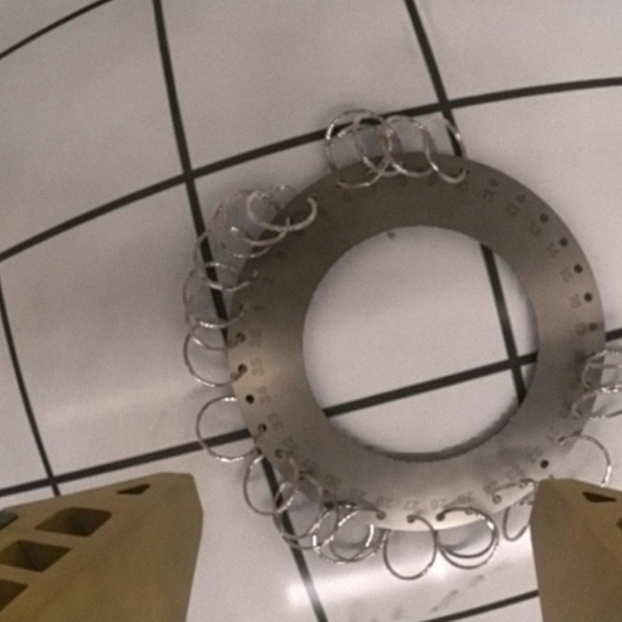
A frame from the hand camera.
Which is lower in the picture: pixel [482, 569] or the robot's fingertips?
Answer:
pixel [482, 569]
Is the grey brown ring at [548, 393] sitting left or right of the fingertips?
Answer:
right
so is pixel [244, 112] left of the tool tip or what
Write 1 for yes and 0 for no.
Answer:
1
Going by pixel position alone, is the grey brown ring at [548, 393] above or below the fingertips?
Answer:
above
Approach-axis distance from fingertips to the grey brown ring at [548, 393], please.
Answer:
85 mm
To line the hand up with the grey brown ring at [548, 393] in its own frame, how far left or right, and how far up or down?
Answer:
right 65 mm; down 30 mm
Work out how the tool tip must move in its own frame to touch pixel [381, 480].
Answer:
right 3 mm; down 59 mm; forward 71 mm
